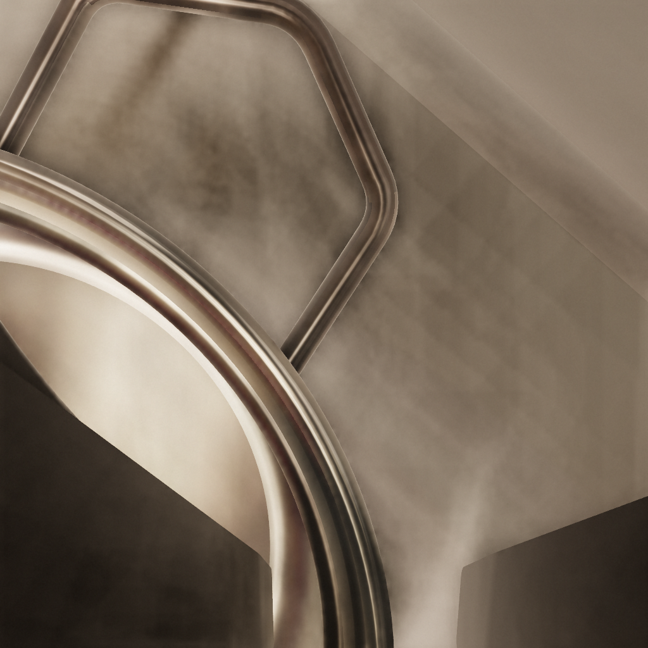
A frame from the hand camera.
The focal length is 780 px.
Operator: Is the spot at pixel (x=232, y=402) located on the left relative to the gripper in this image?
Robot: yes
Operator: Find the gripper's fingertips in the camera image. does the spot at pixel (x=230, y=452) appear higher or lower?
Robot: higher
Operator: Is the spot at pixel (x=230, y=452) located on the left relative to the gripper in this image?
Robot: yes
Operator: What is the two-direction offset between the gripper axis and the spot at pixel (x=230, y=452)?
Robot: left by 17 millimeters, up by 13 millimeters
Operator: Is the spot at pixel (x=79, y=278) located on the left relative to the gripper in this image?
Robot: yes
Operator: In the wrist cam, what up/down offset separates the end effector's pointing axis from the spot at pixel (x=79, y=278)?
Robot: up by 34 millimeters
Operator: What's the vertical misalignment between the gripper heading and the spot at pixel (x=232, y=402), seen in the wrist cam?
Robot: up by 19 millimeters
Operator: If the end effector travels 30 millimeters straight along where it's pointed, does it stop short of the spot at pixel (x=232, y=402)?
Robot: no
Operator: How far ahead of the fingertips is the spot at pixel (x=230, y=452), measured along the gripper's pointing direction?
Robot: about 13 millimeters
